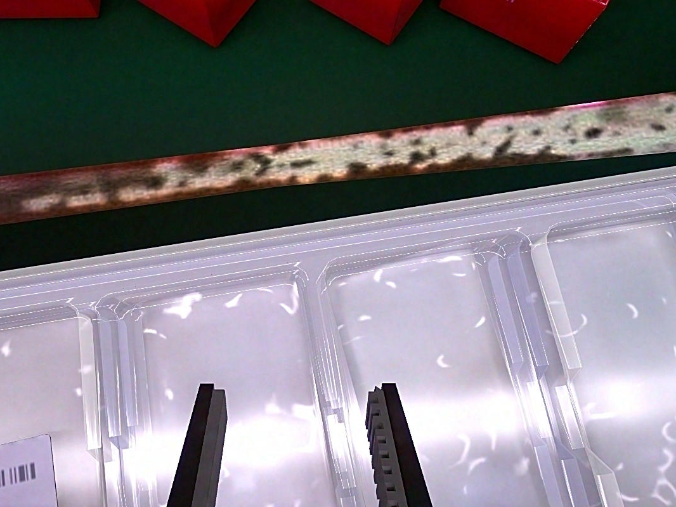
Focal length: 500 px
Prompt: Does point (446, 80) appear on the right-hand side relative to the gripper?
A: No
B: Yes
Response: B: Yes

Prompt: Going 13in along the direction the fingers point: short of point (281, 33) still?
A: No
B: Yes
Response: A: No

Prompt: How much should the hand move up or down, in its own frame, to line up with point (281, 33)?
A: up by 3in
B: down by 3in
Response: A: up by 3in

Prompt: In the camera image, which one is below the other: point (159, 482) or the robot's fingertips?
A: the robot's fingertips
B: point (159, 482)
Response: B: point (159, 482)

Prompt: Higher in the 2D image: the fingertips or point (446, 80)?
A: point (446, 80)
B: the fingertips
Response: A: point (446, 80)

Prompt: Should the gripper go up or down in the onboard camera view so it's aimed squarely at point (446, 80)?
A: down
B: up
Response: B: up

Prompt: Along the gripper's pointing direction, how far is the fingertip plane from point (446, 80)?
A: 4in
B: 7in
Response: B: 7in

